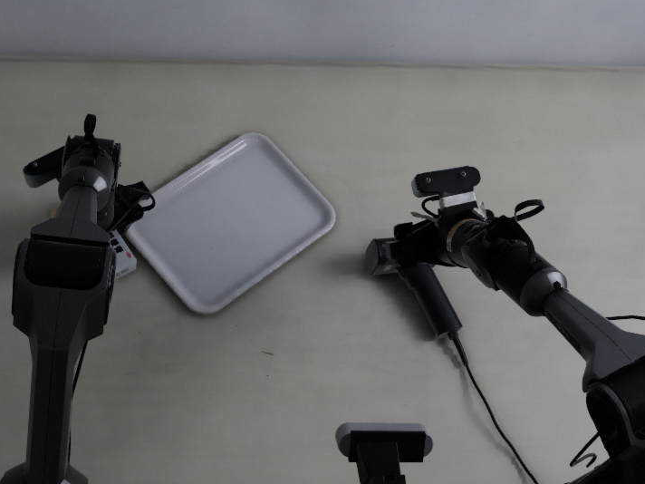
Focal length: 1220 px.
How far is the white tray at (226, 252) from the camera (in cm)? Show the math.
Actual size ≈ 25.9 cm
Opposite edges: (157, 272), (298, 170)
Size in pixels = √((298 - 157)² + (272 - 170)²) = 174 px
Distance = focal length × actual size / size in pixels = 1220 × 25.9 / 174 = 181.6 cm
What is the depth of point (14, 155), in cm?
171.6
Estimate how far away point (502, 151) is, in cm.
186.2
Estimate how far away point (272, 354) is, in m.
1.641
